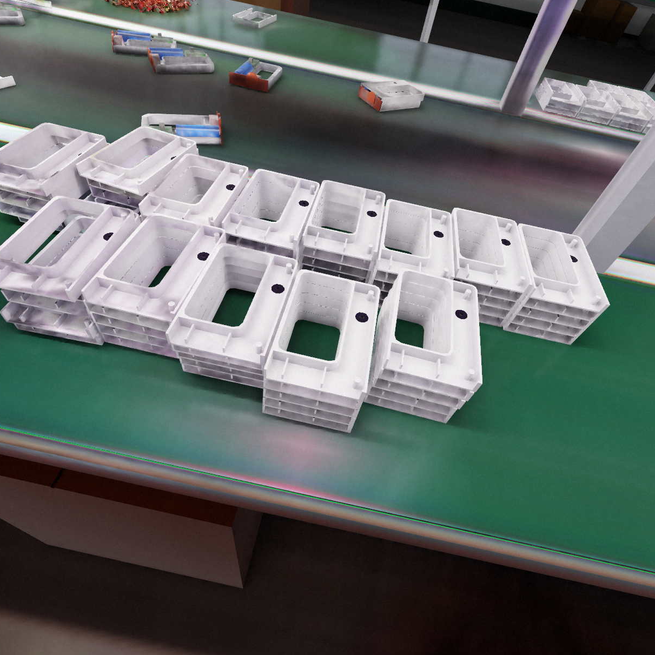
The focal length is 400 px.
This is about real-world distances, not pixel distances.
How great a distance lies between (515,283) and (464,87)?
2.146 feet

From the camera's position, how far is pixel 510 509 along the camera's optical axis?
0.858ft

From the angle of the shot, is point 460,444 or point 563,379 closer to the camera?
point 460,444

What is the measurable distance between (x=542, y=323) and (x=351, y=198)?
0.218 metres

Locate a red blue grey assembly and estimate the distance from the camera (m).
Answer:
(249, 73), 0.633 m

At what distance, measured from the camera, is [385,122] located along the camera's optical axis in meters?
0.640

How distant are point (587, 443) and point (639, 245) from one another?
344mm

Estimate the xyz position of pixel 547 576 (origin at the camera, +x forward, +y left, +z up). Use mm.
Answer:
(926, -514, -580)

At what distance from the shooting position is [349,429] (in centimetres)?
27.7

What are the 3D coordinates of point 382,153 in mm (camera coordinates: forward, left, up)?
(567, -79, 251)

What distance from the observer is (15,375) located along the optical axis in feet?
0.901

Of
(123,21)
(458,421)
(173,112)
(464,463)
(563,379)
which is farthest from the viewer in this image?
(123,21)

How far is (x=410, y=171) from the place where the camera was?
1.791 ft

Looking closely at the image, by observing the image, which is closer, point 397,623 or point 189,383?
point 189,383

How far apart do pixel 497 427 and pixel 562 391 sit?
0.078 meters

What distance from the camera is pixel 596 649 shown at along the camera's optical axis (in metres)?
0.848

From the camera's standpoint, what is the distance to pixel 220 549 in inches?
22.16

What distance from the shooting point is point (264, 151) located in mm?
526
